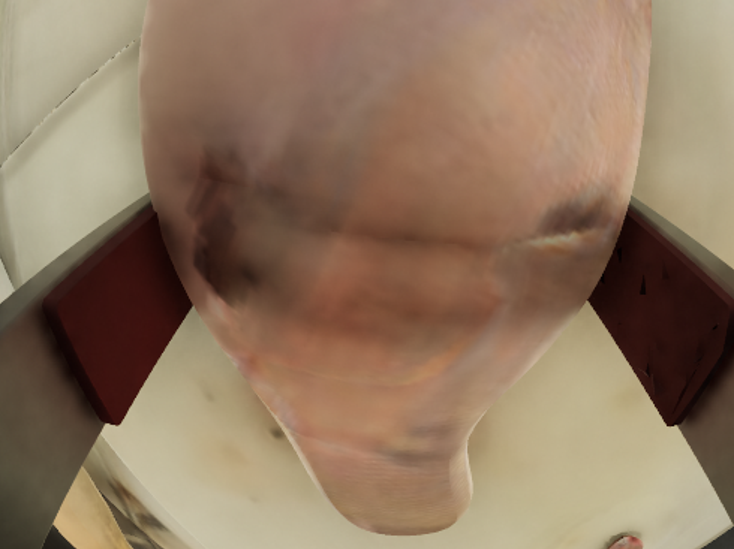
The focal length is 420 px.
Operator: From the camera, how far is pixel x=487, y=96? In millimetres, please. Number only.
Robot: 36
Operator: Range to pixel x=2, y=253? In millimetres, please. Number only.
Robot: 97
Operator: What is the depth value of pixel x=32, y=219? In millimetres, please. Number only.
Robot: 92
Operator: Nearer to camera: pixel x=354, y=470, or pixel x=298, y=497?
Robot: pixel x=354, y=470
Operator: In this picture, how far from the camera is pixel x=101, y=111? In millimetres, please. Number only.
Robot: 82
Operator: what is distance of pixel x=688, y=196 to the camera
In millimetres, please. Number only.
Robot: 79
